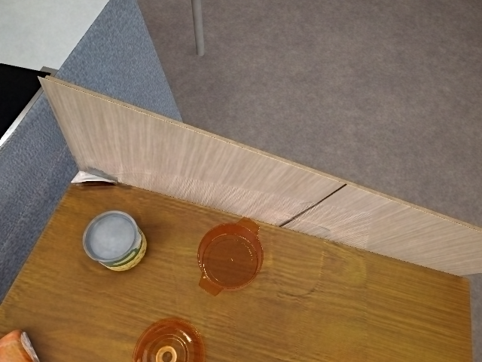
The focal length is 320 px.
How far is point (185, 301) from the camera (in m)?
0.426
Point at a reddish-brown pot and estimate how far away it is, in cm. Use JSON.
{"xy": [238, 254], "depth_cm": 45.4}
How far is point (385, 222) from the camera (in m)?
0.376
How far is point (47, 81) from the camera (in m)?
0.312
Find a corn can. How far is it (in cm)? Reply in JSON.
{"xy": [124, 265], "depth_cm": 42.2}
